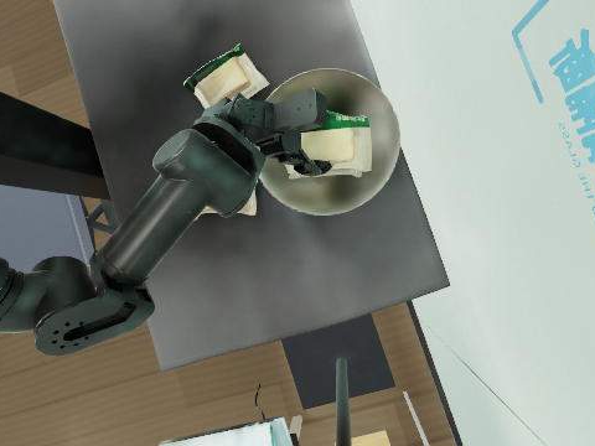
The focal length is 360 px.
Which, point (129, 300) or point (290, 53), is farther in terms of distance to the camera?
point (290, 53)

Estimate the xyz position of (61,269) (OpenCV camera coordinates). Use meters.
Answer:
(-0.317, 0.063, 0.465)

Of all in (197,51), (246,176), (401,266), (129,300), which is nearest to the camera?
(129,300)

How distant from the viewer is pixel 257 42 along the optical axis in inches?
33.96

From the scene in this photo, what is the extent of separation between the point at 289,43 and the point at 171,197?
57.1 centimetres

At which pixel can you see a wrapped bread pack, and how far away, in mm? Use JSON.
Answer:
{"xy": [210, 82], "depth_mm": 804}

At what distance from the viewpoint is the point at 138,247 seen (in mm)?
467

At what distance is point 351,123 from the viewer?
2.274 ft

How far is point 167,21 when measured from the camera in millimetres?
888

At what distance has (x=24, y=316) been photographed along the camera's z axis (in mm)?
418

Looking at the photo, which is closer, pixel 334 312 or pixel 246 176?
pixel 246 176

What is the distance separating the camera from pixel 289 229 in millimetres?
843

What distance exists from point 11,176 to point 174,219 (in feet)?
1.973

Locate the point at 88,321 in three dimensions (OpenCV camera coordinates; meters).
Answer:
(-0.259, 0.122, 0.432)

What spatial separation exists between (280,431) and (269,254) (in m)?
0.364

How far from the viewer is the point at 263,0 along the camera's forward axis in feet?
2.834

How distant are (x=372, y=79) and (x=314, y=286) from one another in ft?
1.596

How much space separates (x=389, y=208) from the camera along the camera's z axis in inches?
32.32
